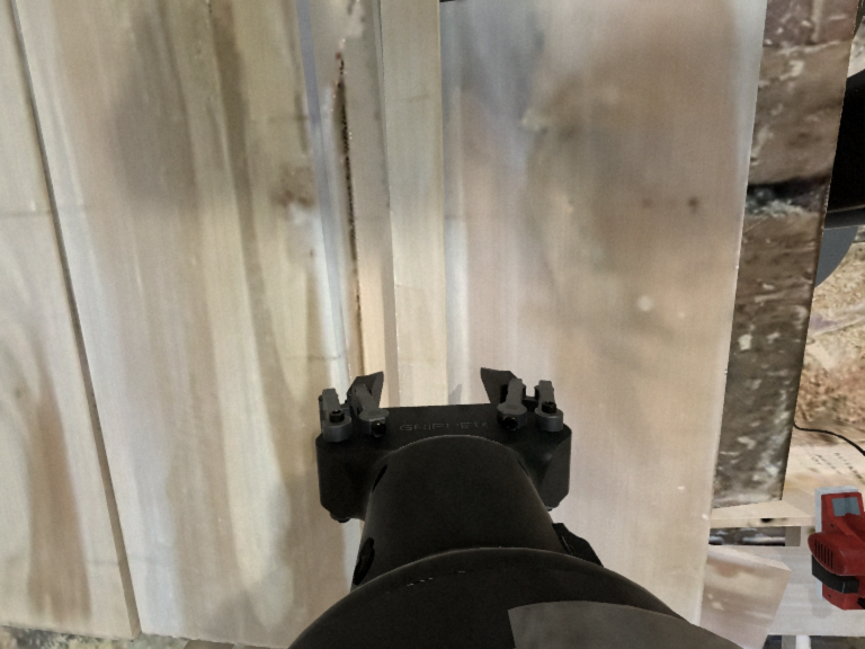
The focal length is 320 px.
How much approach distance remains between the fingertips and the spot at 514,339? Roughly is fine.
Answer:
About 2 cm
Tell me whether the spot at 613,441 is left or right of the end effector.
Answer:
Right
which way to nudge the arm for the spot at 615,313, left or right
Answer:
Right
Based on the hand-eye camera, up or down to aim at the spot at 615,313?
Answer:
Up
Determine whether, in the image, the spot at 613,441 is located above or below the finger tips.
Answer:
Below
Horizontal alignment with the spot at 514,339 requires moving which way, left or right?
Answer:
Right
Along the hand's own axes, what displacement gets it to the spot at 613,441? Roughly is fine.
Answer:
15 cm right, then 6 cm down, then 1 cm forward
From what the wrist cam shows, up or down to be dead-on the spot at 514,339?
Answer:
Up
